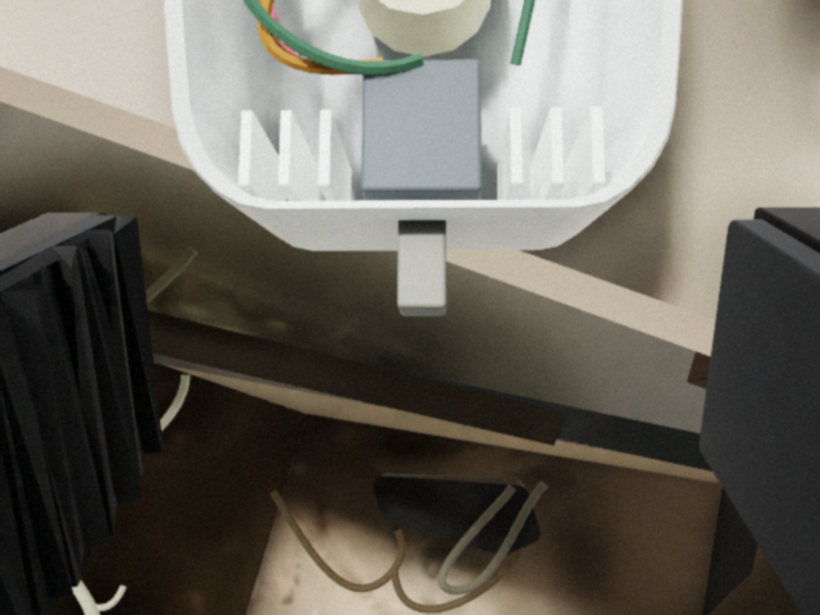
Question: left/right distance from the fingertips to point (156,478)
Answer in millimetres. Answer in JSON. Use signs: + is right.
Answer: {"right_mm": -153}

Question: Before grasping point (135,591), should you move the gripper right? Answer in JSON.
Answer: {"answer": false}

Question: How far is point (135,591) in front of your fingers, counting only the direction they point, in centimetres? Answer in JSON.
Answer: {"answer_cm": 25.9}

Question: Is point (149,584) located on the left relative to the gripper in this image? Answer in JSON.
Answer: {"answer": true}

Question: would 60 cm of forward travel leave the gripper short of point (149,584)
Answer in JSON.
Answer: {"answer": false}

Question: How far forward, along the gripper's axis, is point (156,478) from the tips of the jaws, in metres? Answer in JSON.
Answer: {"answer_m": 0.280}

